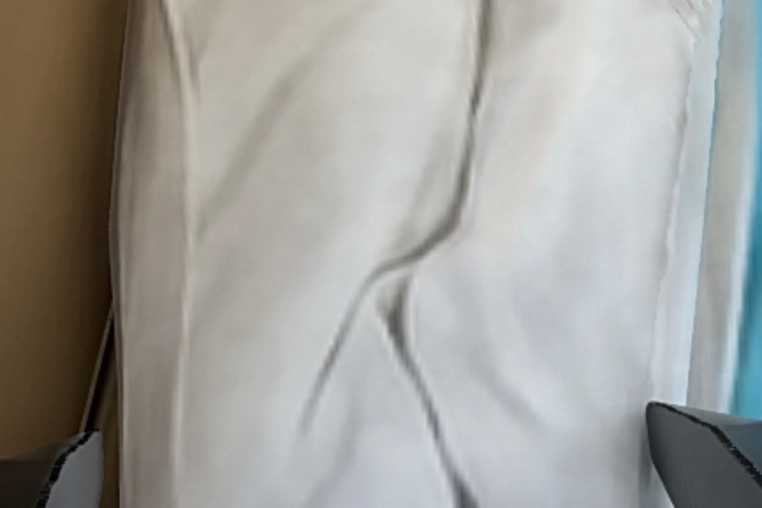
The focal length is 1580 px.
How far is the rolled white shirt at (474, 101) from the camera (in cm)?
25.6
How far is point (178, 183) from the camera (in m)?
0.254
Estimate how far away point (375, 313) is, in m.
0.236
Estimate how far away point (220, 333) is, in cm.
24.1
